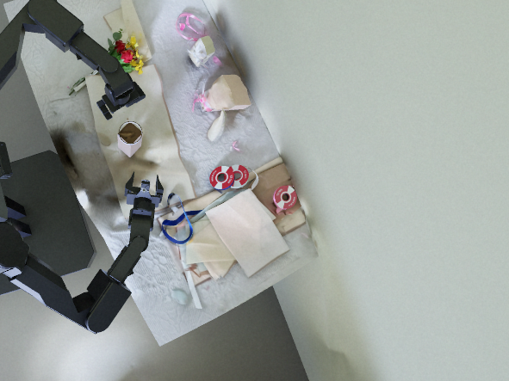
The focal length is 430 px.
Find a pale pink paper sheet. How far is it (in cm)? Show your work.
Position in the image: (253, 224)
Edge pixels: (229, 199), (272, 262)
Apparent size = sqrt((272 - 229)^2 + (262 - 199)^2) = 76 px
Real size ≈ 28.9 cm
Distance = focal length * real size / apparent size = 430 * 28.9 / 76 = 163.5 cm
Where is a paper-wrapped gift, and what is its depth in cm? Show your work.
Position in the image: (222, 89)
Edge pixels: (199, 95), (247, 90)
Apparent size = sqrt((247 - 199)^2 + (95 - 90)^2) = 48 px
Real size ≈ 18.8 cm
Distance = focal length * real size / apparent size = 430 * 18.8 / 48 = 168.4 cm
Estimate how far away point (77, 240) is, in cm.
195.9
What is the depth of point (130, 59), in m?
1.614
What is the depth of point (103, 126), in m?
1.613
